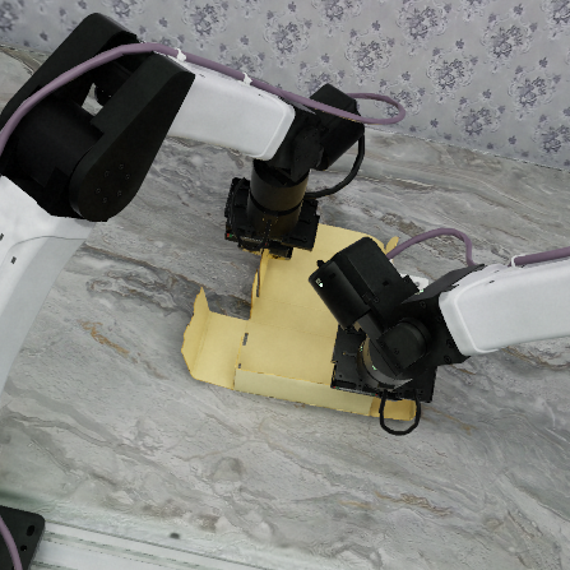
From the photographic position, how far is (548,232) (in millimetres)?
1248

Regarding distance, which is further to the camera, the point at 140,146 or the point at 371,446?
the point at 371,446

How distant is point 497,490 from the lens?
94.3 cm

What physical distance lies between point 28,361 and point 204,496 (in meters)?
0.241

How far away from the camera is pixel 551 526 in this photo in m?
0.922

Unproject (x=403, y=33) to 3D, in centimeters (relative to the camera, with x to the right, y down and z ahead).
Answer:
(16.1, -34.0, 127.4)

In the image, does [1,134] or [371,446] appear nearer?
[1,134]

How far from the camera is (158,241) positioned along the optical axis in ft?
3.681

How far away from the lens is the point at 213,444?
0.930m

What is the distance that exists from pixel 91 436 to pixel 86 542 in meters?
0.111

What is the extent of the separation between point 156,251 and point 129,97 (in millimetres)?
482

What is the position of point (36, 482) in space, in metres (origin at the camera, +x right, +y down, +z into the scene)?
(-0.234, 0.186, 0.869)

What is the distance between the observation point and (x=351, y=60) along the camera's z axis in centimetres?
131.3

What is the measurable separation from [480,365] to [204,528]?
1.256ft

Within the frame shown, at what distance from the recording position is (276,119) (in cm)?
80.3

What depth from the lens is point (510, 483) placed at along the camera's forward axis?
3.119 ft

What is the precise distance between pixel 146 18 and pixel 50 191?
74.7cm

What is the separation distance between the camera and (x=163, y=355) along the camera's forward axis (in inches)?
39.39

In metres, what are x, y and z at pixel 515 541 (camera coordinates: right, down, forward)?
(0.226, 0.252, 0.903)
